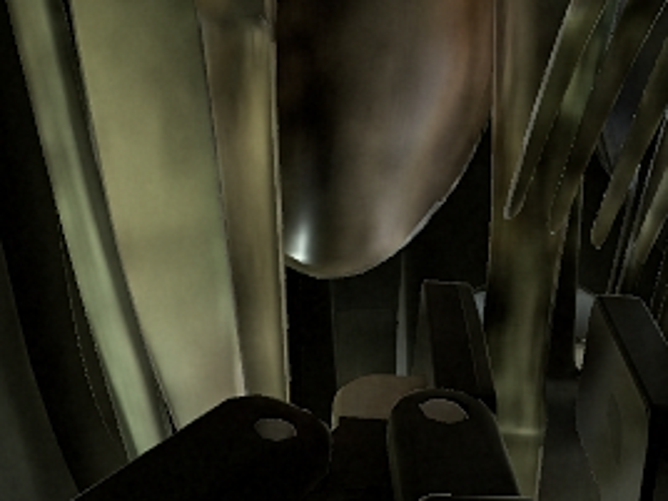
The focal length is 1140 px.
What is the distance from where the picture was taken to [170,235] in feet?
0.58

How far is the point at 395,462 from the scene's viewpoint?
116mm

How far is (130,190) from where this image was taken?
17.3 centimetres

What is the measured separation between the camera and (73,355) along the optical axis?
198mm

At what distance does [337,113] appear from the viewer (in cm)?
17.8

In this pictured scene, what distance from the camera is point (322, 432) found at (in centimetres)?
11.8

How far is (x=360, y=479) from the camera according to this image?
119mm

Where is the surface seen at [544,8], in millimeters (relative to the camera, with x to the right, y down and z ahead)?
(28, -32, 150)

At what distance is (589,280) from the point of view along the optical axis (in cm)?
20.4

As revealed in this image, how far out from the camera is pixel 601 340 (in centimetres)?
15.9
